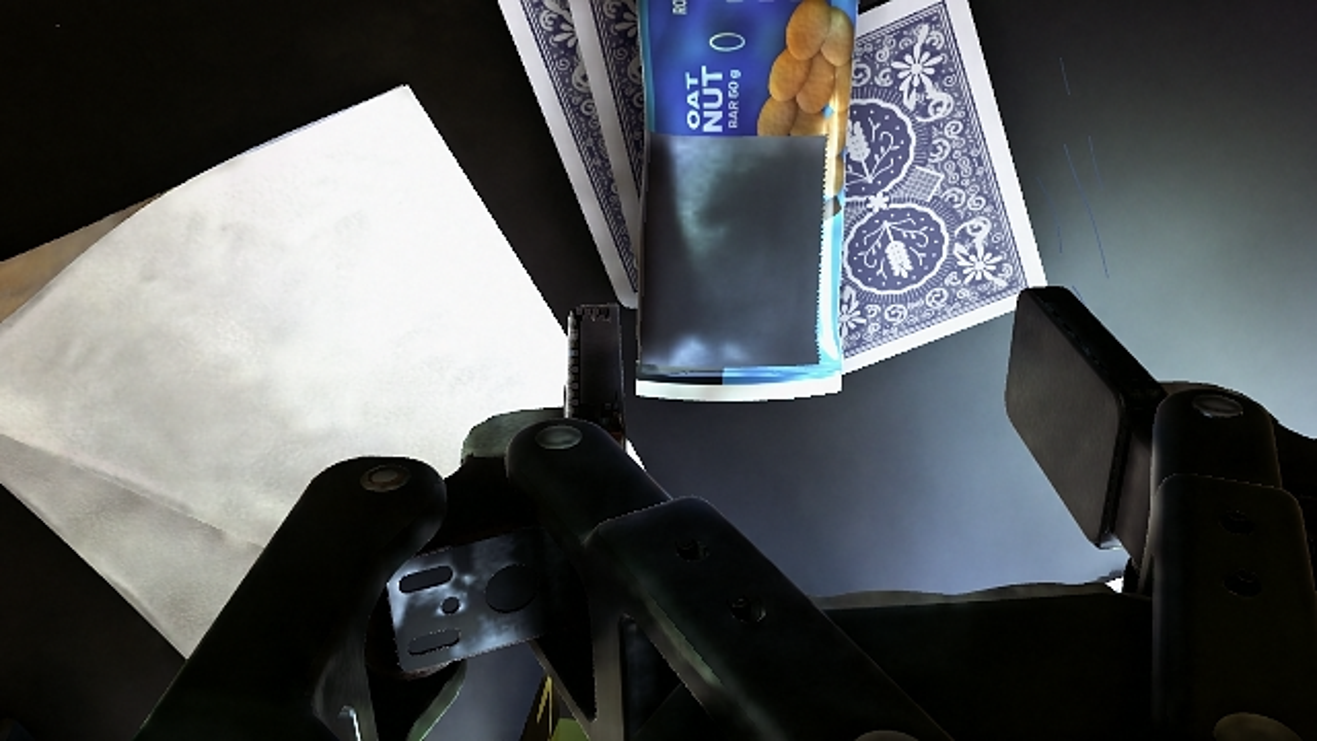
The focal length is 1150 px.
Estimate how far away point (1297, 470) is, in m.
0.13
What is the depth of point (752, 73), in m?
0.23
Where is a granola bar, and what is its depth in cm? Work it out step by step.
Pixel: (748, 295)
Edge pixels: (640, 200), (843, 200)
Span in the image = 843 − 640 = 203 px
Actual span ≈ 4.5 cm
Depth = focal length × actual span ÷ span in the image = 1150 × 4.5 ÷ 203 = 25.5 cm
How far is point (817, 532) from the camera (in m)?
0.35
